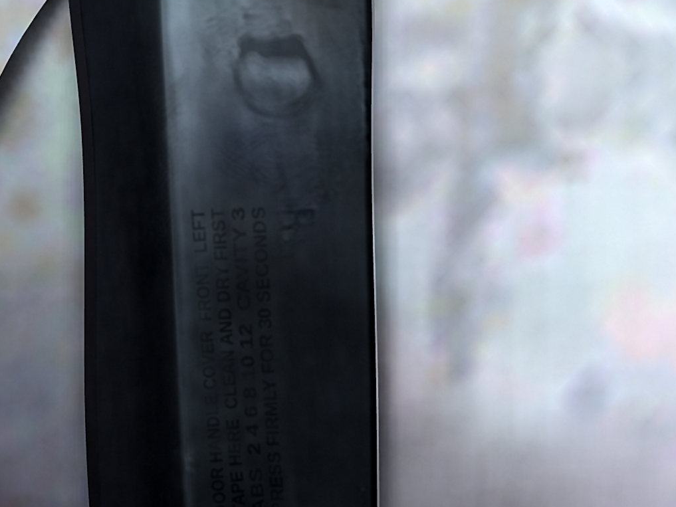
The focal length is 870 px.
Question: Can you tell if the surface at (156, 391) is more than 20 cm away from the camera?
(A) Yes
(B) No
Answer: B

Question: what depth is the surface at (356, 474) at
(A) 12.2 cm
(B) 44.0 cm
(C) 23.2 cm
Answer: A

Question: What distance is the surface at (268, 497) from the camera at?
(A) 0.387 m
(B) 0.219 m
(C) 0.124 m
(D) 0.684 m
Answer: C

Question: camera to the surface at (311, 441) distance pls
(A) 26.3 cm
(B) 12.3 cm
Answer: B

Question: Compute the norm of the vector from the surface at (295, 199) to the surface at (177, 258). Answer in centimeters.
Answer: 1.8 cm.

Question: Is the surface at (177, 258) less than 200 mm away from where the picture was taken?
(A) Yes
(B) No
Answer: A

